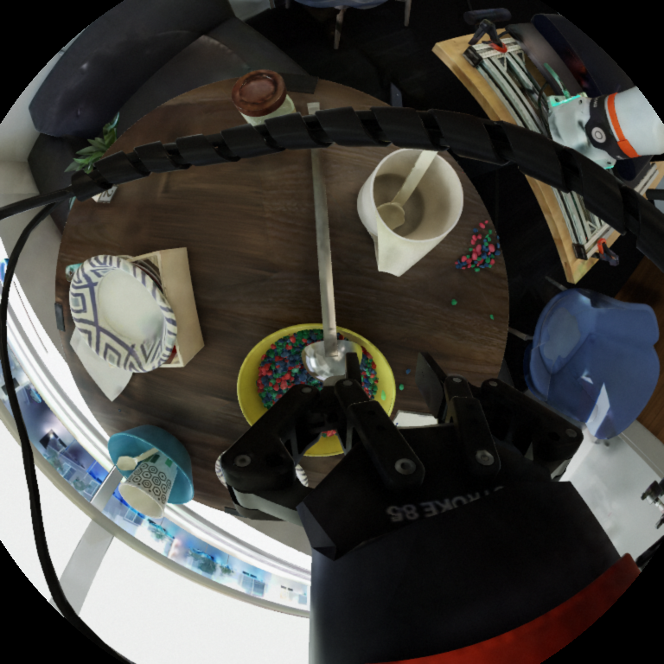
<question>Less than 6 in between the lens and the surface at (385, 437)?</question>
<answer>yep</answer>
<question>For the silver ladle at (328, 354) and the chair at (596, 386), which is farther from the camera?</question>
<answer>Between the silver ladle at (328, 354) and the chair at (596, 386), the more distant from the lens is the chair.</answer>
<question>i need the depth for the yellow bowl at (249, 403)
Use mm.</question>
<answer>The yellow bowl at (249, 403) sits 300 mm from the camera.</answer>
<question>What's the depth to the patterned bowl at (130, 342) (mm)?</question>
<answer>In camera coordinates, the patterned bowl at (130, 342) has a depth of 280 mm.</answer>
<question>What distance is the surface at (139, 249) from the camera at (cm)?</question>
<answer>The surface at (139, 249) appears at a camera distance of 28.5 cm.</answer>
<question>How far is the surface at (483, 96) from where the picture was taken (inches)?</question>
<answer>Relative to the camera, the surface at (483, 96) sits at a depth of 12.7 in.</answer>
